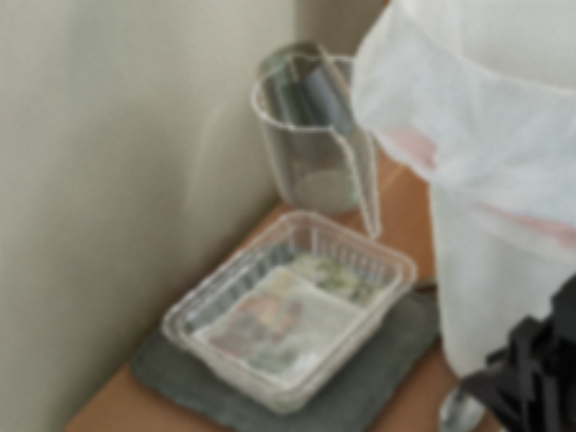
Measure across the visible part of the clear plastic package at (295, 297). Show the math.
Physical size ≈ 17.6 cm
Endpoints: (218, 378), (358, 232)
Apparent size = √((358 − 218)² + (378 − 232)²) = 202 px
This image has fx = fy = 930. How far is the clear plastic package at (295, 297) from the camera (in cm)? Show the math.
Distance = focal length × physical size ÷ apparent size = 930 × 17.6 ÷ 202 = 81.0 cm
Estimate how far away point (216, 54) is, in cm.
83.7
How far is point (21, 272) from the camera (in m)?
0.698
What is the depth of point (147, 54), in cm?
74.8
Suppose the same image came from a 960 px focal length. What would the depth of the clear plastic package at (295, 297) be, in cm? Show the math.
Distance = focal length × physical size ÷ apparent size = 960 × 17.6 ÷ 202 = 83.6 cm
